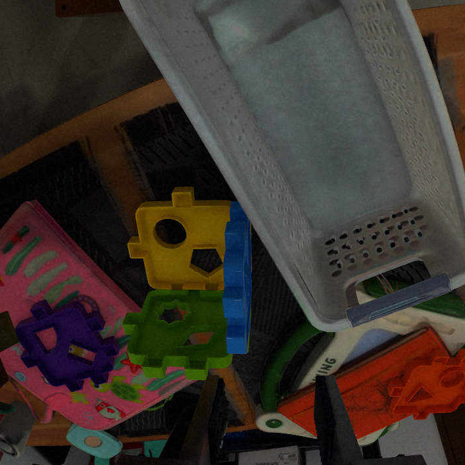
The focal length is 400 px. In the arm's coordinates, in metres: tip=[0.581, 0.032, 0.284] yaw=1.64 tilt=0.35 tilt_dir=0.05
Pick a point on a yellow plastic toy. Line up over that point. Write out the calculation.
Yellow plastic toy: at (191, 288)
Spot straight below the gripper: (272, 206)
Error right in the picture ≈ -0.082 m
Error up in the picture ≈ -0.084 m
Picture right, in the arm's axes = (cos(yaw), sin(yaw)) = (cos(1.64), sin(1.64)) = (-0.069, 0.998)
Picture up, in the arm's axes = (-sin(yaw), cos(yaw)) = (-0.998, -0.069)
Move = error right × picture right + error up × picture up = -0.082 × (-0.069, 0.998) + (-0.084) × (-0.998, -0.069) = (0.089, -0.076) m
Goal = tip + move = (0.581, 0.032) + (0.089, -0.076) = (0.670, -0.044) m
Length of the move = √(0.089² + (-0.076)²) = 0.117 m
Lined up before the move (within 0.02 m)? 0.117 ≥ 0.02, so no
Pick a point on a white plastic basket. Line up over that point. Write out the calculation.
White plastic basket: at (288, 62)
Spot straight below the gripper: (272, 206)
Error right in the picture ≈ 0.013 m
Error up in the picture ≈ 0.132 m
Picture right, in the arm's axes = (cos(yaw), sin(yaw)) = (cos(1.64), sin(1.64)) = (-0.069, 0.998)
Picture up, in the arm's axes = (-sin(yaw), cos(yaw)) = (-0.998, -0.069)
Move = error right × picture right + error up × picture up = 0.013 × (-0.069, 0.998) + 0.132 × (-0.998, -0.069) = (-0.133, 0.004) m
Goal = tip + move = (0.581, 0.032) + (-0.133, 0.004) = (0.448, 0.036) m
Length of the move = √((-0.133)² + 0.004²) = 0.133 m
Lined up before the move (within 0.02 m)? 0.133 ≥ 0.02, so no
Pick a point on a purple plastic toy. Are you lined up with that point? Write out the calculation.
Purple plastic toy: at (70, 331)
Spot straight below the gripper: (272, 206)
Error right in the picture ≈ -0.225 m
Error up in the picture ≈ -0.126 m
Picture right, in the arm's axes = (cos(yaw), sin(yaw)) = (cos(1.64), sin(1.64)) = (-0.069, 0.998)
Picture up, in the arm's axes = (-sin(yaw), cos(yaw)) = (-0.998, -0.069)
Move = error right × picture right + error up × picture up = -0.225 × (-0.069, 0.998) + (-0.126) × (-0.998, -0.069) = (0.141, -0.216) m
Goal = tip + move = (0.581, 0.032) + (0.141, -0.216) = (0.722, -0.184) m
Length of the move = √(0.141² + (-0.216)²) = 0.258 m
Lined up (within 0.02 m)? 0.258 ≥ 0.02, so no
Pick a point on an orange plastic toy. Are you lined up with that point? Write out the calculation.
Orange plastic toy: at (439, 402)
Spot straight below the gripper: (272, 206)
Error right in the picture ≈ 0.220 m
Error up in the picture ≈ -0.249 m
Picture right, in the arm's axes = (cos(yaw), sin(yaw)) = (cos(1.64), sin(1.64)) = (-0.069, 0.998)
Picture up, in the arm's axes = (-sin(yaw), cos(yaw)) = (-0.998, -0.069)
Move = error right × picture right + error up × picture up = 0.220 × (-0.069, 0.998) + (-0.249) × (-0.998, -0.069) = (0.233, 0.237) m
Goal = tip + move = (0.581, 0.032) + (0.233, 0.237) = (0.814, 0.269) m
Length of the move = √(0.233² + 0.237²) = 0.332 m
Lined up (within 0.02 m)? 0.332 ≥ 0.02, so no
